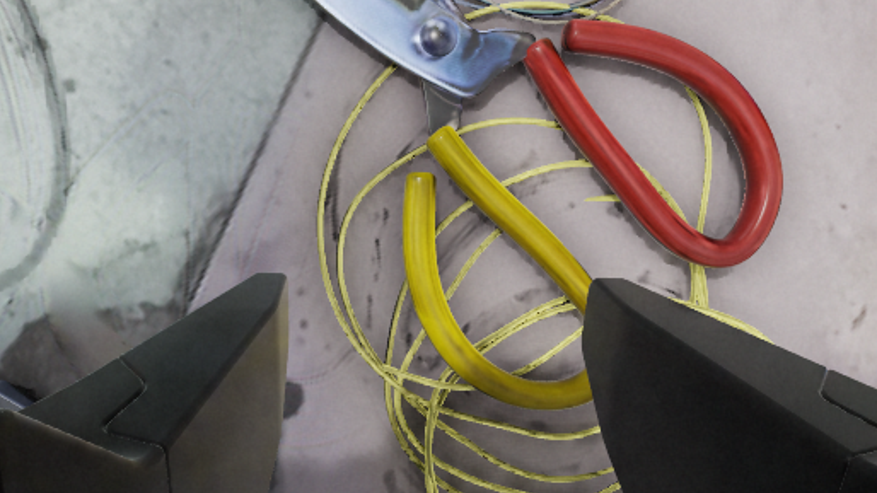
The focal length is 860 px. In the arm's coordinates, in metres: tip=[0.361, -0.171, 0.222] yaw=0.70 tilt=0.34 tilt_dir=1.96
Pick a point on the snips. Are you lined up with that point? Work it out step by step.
Snips: pixel (432, 33)
Going straight down, the gripper lands at: (331, 231)
Offset right in the image ~ 0.028 m
Offset up in the image ~ 0.060 m
Image right, in the arm's axes = (cos(yaw), sin(yaw)) = (cos(0.70), sin(0.70)) = (0.765, 0.644)
Image up, in the arm's axes = (-sin(yaw), cos(yaw)) = (-0.644, 0.765)
Move = offset right * image right + offset up * image up = 0.028 * (0.765, 0.644) + 0.060 * (-0.644, 0.765) = (-0.017, 0.064) m
New position = tip + move = (0.361, -0.171) + (-0.017, 0.064) = (0.344, -0.107) m
Distance to move = sqrt((-0.017)**2 + 0.064**2) = 0.066 m
Lined up (within 0.02 m)? 0.066 >= 0.02, so no
